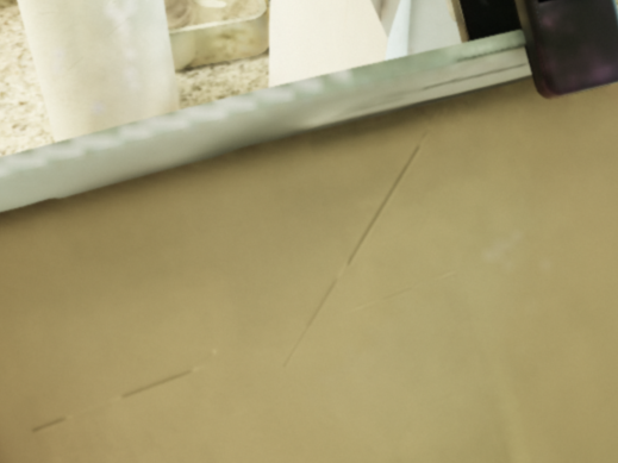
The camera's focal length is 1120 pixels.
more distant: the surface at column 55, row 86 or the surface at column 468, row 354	surface at column 55, row 86
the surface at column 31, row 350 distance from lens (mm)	276
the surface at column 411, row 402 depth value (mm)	291
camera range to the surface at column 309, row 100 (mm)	253
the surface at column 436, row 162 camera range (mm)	293
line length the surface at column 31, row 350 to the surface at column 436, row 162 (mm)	113
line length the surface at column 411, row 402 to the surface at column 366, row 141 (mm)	69
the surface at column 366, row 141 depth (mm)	290
